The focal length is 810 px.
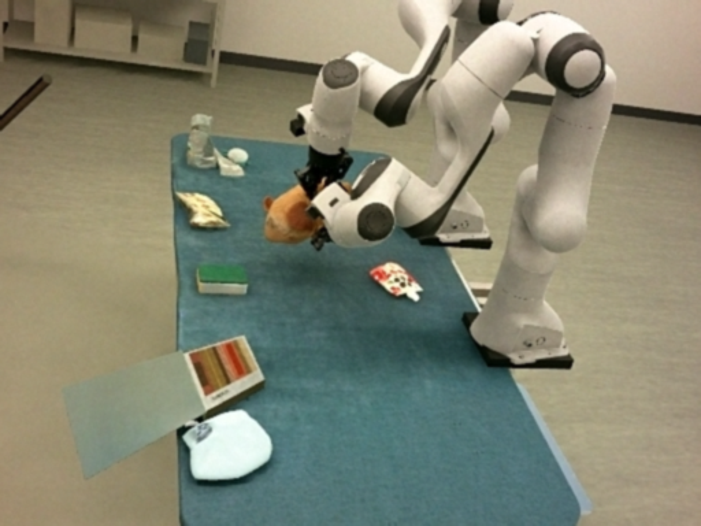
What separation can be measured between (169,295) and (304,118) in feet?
5.112

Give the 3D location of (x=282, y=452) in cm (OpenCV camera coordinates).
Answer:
(-11.7, 32.7, 139.7)

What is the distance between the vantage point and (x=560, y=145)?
1.531m

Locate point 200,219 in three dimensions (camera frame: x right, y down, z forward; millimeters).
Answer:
(-369, -106, 1996)

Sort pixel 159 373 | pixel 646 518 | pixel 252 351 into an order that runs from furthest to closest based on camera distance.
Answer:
1. pixel 646 518
2. pixel 252 351
3. pixel 159 373

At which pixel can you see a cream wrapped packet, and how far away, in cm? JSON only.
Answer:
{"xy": [195, 202], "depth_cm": 205.9}

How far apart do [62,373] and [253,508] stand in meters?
1.462

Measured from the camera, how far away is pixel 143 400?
55.32 inches

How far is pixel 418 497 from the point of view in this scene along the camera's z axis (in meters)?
1.371

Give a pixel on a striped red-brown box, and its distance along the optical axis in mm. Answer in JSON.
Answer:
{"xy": [225, 376], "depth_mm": 1504}

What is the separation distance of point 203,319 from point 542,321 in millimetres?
720

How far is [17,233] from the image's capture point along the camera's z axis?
3149 millimetres

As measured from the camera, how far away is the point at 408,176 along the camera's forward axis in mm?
1516

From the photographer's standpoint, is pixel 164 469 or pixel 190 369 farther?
pixel 164 469

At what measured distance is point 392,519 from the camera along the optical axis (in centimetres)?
131.8

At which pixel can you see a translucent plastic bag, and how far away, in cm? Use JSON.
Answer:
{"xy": [199, 129], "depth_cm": 220.5}

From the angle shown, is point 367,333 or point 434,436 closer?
point 434,436

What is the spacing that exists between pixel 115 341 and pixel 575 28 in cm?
188.5

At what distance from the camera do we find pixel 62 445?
7.494 feet

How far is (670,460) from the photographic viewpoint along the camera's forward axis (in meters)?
2.775
